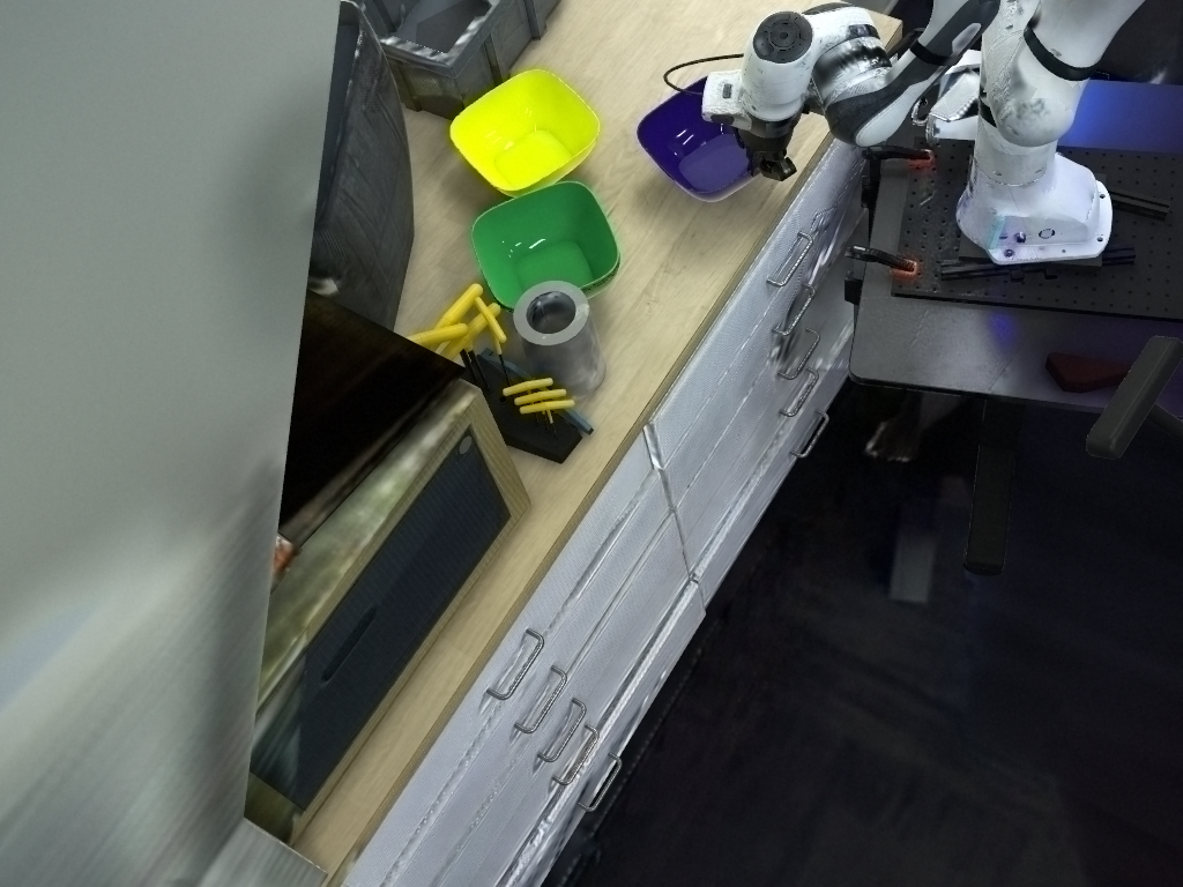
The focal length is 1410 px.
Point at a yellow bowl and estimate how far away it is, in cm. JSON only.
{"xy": [505, 141], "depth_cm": 226.3}
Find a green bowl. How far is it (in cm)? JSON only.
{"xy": [520, 248], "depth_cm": 213.9}
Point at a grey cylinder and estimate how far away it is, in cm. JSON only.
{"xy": [552, 338], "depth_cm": 189.9}
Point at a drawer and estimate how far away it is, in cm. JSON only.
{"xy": [498, 751], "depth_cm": 208.0}
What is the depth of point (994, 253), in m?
2.103
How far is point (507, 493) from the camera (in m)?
1.877
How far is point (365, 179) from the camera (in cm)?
198.8
